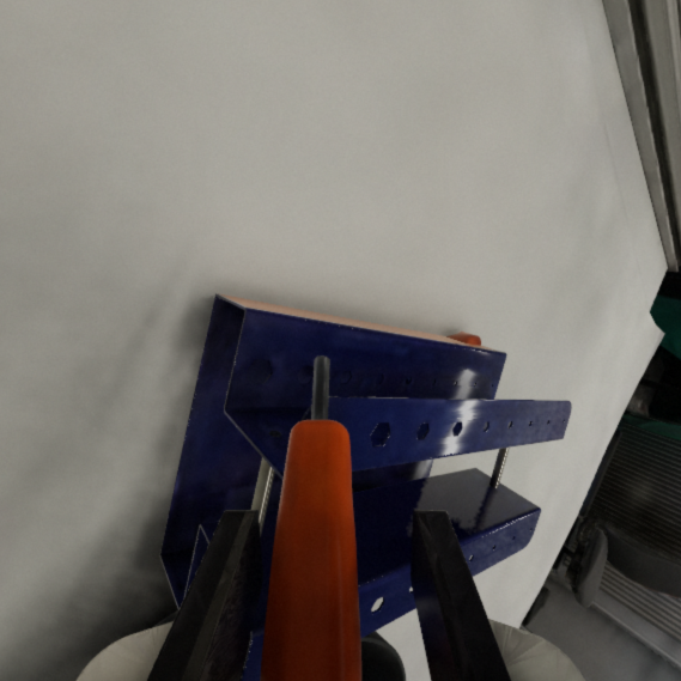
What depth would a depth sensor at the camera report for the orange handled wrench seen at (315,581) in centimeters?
~7.3 centimeters
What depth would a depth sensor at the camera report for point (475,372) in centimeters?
~23.6 centimeters
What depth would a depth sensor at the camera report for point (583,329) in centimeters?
~41.1 centimeters
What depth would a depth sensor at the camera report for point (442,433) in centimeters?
~14.3 centimeters
